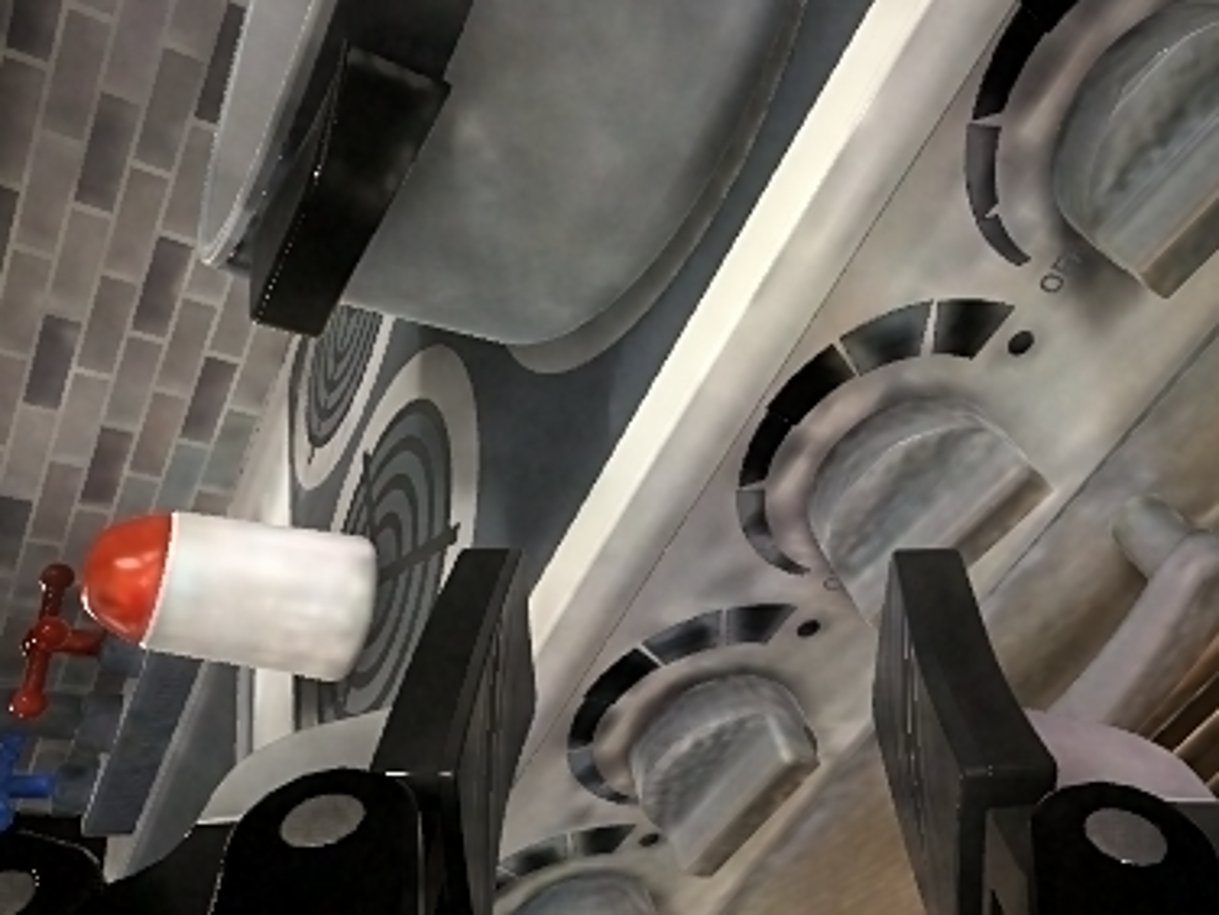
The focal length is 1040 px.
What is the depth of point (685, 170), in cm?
14.5
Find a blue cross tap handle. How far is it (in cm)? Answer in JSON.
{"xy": [4, 757], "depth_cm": 44.2}
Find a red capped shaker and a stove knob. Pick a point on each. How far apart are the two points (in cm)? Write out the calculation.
Red capped shaker: pixel (189, 601), depth ≈ 22.5 cm
Stove knob: pixel (1133, 147), depth ≈ 14.8 cm
Gap in the image plane ≈ 18.7 cm
Depth gap = 22.5 − 14.8 = 7.7 cm
Distance = √(gap in the image plane² + depth gap²) = √(18.7² + 7.7²) = 20.2 cm
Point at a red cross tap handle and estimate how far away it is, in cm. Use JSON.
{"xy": [53, 627], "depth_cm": 38.6}
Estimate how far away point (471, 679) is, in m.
0.086
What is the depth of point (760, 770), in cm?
20.3
